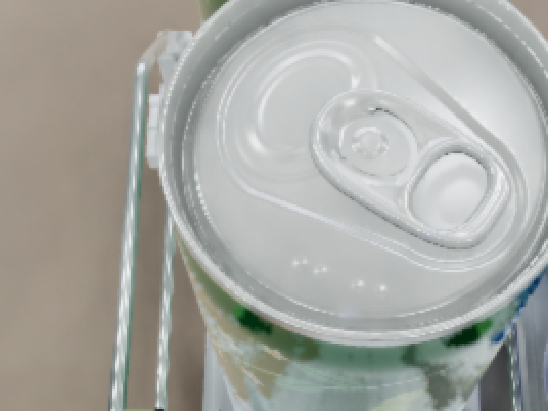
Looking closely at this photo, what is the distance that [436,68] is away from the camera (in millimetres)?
132

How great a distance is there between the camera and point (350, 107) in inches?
5.11

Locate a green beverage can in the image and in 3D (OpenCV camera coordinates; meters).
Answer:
(369, 272), at (0.011, 0.008, 0.123)

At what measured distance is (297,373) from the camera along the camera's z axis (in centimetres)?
13.5

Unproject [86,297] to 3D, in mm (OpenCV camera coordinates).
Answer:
(-47, 23, 270)

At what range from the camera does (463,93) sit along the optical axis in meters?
0.131

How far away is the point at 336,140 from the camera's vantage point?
0.422ft

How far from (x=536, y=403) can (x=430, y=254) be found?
13.4 centimetres

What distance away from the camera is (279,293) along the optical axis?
0.404 feet

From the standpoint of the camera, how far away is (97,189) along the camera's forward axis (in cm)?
28.1

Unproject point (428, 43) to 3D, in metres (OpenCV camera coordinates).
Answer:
(0.020, -0.021, 0.134)

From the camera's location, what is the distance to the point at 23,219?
0.278 metres
